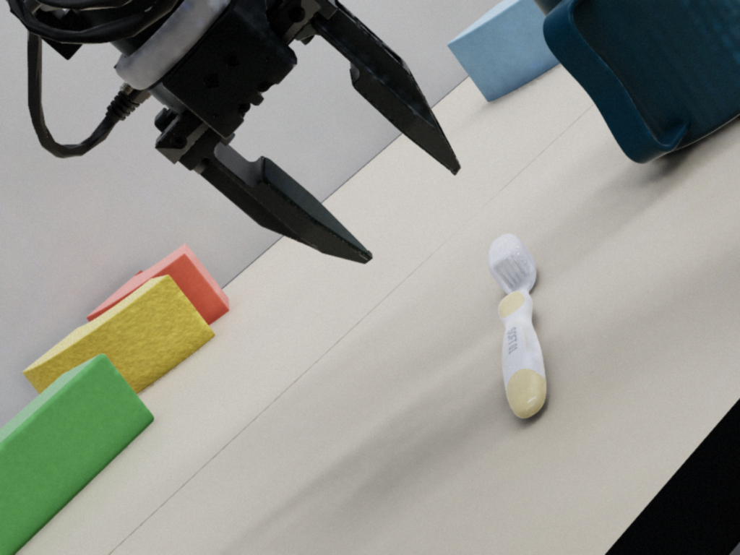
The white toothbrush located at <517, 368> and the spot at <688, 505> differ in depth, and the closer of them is the spot at <688, 505>.
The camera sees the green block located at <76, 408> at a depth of 98.8 centimetres.
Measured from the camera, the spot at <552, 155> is 93.5 centimetres away.
